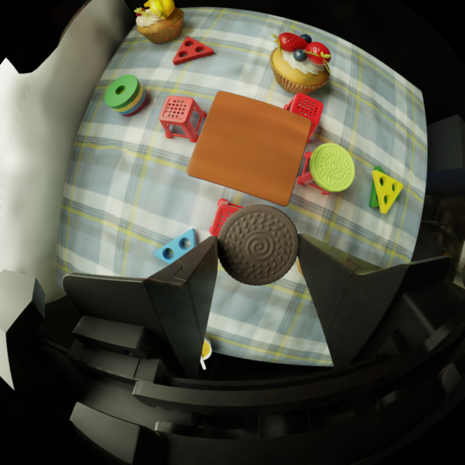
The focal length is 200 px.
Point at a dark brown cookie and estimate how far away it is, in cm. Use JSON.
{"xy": [242, 251], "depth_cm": 10.6}
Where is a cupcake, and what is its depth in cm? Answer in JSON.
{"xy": [169, 17], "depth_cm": 13.1}
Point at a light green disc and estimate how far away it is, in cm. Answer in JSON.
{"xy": [330, 165], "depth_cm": 14.8}
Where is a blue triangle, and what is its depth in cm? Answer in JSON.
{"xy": [160, 254], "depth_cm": 20.1}
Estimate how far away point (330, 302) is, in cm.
7.1
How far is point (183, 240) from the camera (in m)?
0.208
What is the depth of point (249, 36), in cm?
17.2
